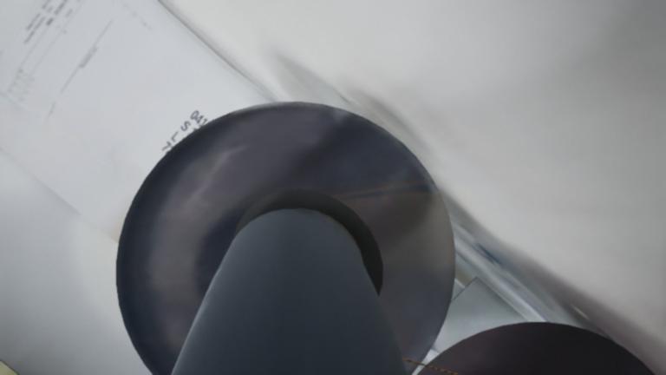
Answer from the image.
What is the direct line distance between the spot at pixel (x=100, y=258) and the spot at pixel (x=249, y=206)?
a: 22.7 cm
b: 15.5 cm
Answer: a
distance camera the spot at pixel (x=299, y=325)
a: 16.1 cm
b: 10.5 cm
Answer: b
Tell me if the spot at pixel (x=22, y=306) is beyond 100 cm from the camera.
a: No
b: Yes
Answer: a
